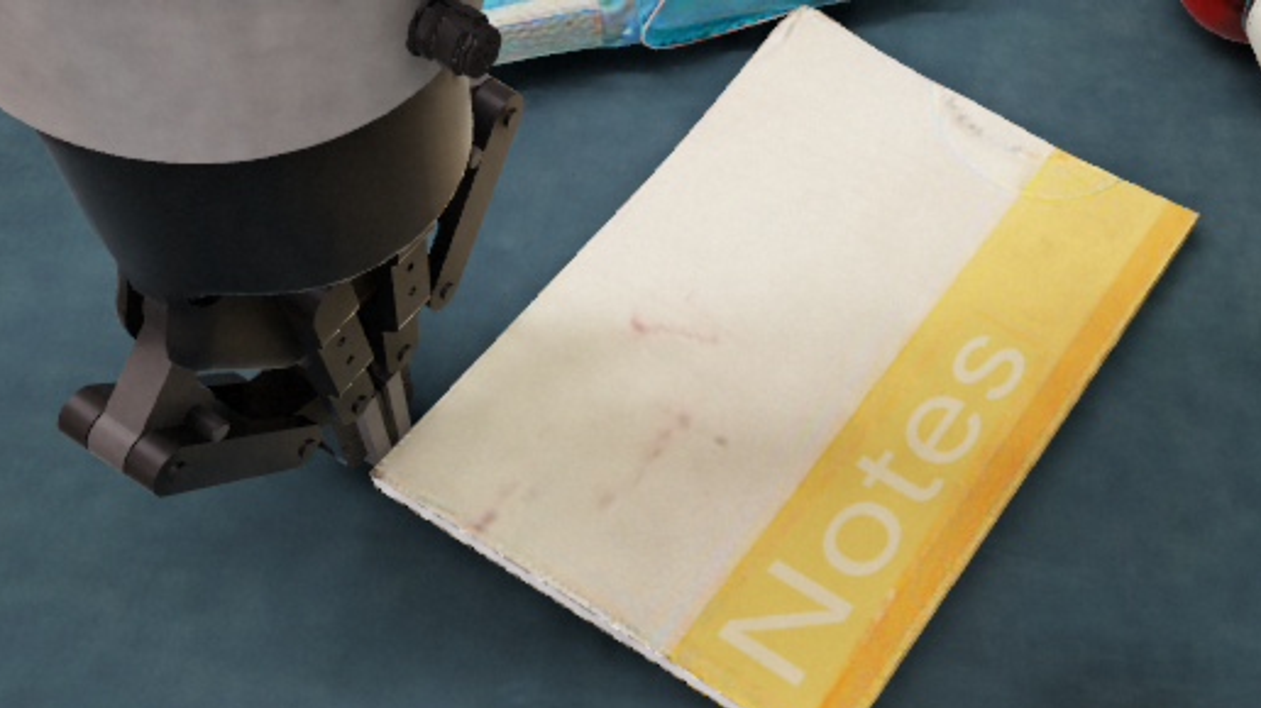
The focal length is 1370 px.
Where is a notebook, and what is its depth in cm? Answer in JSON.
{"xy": [924, 264], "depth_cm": 40.1}
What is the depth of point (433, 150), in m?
0.24
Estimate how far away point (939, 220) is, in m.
0.41
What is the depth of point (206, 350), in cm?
26.2
